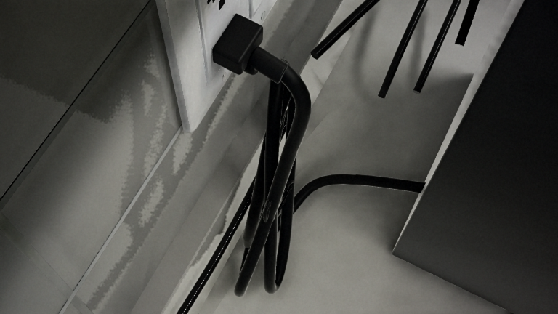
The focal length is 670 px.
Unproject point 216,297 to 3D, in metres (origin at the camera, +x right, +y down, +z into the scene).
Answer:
(-0.049, 0.110, 0.524)

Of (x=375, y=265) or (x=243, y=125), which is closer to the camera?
(x=243, y=125)

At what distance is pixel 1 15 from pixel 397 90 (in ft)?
1.53

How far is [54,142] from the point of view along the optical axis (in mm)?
243

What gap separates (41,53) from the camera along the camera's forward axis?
0.21m

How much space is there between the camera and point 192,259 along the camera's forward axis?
1.421 feet

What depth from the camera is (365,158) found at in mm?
583

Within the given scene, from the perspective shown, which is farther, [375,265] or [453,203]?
[375,265]

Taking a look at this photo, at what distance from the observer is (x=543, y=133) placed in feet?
1.07

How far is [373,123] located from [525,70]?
0.30m

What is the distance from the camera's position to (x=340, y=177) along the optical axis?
53.6cm

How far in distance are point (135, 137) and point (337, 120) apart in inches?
12.35

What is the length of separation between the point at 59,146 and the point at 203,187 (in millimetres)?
206

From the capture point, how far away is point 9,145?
8.60 inches

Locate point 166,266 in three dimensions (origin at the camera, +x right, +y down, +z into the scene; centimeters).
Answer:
(-7.2, 7.1, 43.0)

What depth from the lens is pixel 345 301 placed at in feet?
1.72

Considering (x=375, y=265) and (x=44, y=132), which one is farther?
(x=375, y=265)
